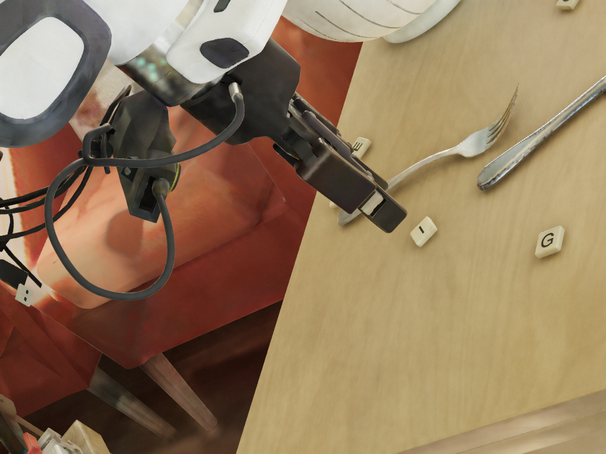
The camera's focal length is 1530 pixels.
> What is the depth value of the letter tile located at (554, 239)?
99.3 centimeters
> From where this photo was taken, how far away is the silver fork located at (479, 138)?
114.5 centimeters
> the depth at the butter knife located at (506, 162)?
108.8 centimeters
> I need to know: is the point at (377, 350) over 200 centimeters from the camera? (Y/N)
N
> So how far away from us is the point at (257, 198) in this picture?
234.6 centimeters
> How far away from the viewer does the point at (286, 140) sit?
102.6 centimeters
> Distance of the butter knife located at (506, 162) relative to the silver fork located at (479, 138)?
6.2 centimeters
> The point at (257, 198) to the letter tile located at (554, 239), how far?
137.4 centimeters
